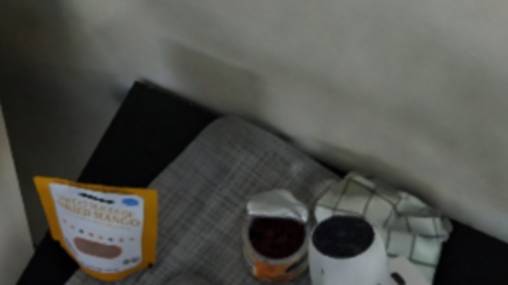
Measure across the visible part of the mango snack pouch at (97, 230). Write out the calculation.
Physical size: about 13.6 cm
Edge pixels: (50, 225), (157, 238)
Apparent size = sqrt((157 - 50)^2 + (238 - 225)^2) = 108 px
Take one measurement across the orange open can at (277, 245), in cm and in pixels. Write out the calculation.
Physical size: about 11.4 cm
Edge pixels: (277, 190), (277, 282)
Apparent size = 282 - 190 = 92 px
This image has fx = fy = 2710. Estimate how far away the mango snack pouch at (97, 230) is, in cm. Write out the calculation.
Depth = focal length * physical size / apparent size = 2710 * 13.6 / 108 = 341.3 cm
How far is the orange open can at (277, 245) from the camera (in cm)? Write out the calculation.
Depth = focal length * physical size / apparent size = 2710 * 11.4 / 92 = 335.8 cm
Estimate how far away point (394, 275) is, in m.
3.105
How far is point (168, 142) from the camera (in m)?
3.417
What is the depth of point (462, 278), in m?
3.371
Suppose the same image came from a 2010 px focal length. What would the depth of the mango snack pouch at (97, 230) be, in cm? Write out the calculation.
Depth = focal length * physical size / apparent size = 2010 * 13.6 / 108 = 253.1 cm
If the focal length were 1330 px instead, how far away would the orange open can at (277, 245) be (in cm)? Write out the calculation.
Depth = focal length * physical size / apparent size = 1330 * 11.4 / 92 = 164.8 cm
